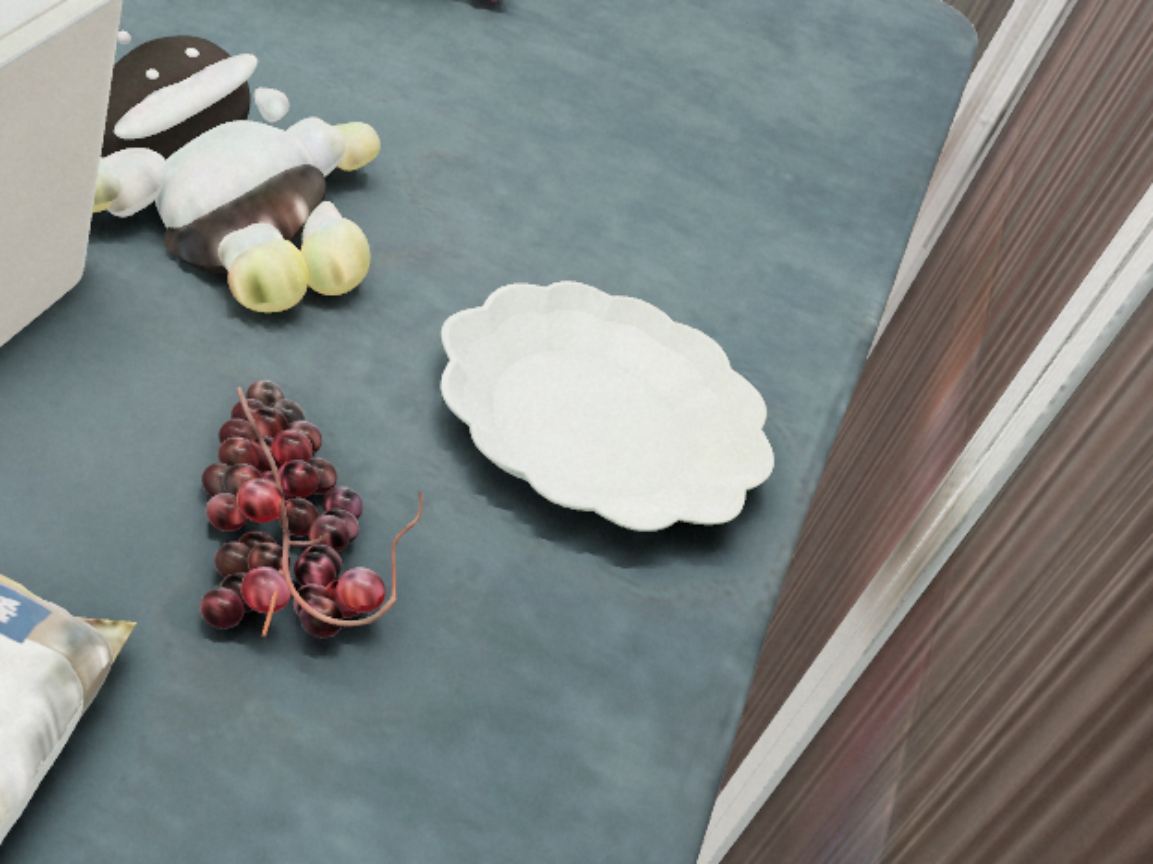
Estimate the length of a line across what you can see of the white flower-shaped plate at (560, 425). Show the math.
True span ≈ 17.1 cm
Edge pixels: (445, 351), (774, 460)
Span in pixels = √((774 - 445)² + (460 - 351)²) = 347 px
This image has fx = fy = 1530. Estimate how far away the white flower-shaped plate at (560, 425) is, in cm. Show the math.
Depth = focal length × true span / span in pixels = 1530 × 17.1 / 347 = 75.4 cm
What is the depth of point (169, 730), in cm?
58.7
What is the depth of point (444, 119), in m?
0.93
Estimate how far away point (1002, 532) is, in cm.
92.3
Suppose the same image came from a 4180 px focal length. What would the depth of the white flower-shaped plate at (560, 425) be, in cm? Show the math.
Depth = focal length × true span / span in pixels = 4180 × 17.1 / 347 = 206.0 cm
